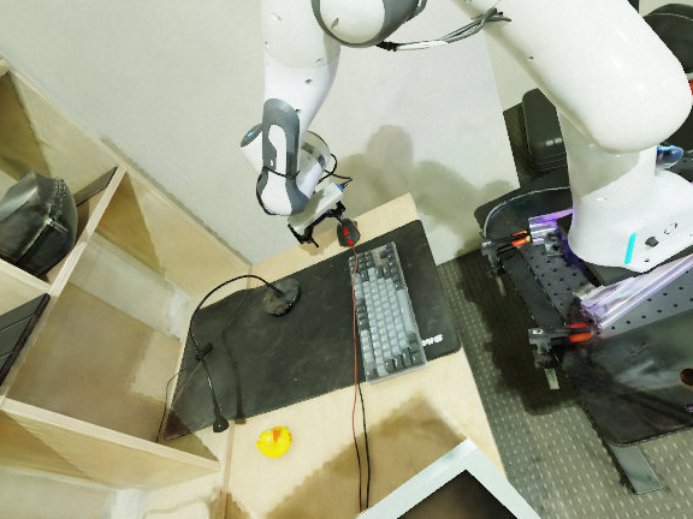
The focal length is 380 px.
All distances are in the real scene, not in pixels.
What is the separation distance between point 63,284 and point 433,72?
1.13 meters

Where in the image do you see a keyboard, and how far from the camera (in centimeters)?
(380, 345), 82.3 centimeters

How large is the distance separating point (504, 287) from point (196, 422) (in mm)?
861

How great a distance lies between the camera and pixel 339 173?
144.8cm

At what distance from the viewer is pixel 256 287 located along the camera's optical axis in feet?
3.91

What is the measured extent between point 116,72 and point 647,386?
4.832ft

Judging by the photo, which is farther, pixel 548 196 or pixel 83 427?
pixel 548 196

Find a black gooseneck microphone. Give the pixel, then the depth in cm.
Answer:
[291,297], 106.7 cm

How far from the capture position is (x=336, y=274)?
3.494ft

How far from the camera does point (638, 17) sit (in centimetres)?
40.1

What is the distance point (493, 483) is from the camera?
18.9 cm

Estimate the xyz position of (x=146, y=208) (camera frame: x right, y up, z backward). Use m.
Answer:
(-0.541, 0.138, -1.045)

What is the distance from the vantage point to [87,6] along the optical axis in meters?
1.01

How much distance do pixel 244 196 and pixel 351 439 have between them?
1.02 meters

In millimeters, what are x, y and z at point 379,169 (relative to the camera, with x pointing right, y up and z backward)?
(126, 339, -1453)

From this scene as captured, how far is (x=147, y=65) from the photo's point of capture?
1123mm

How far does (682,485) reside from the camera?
1.05 metres

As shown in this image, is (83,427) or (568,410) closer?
(83,427)

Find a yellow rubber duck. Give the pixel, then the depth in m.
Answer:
(276,447), 0.814 m

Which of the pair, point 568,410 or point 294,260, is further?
point 568,410
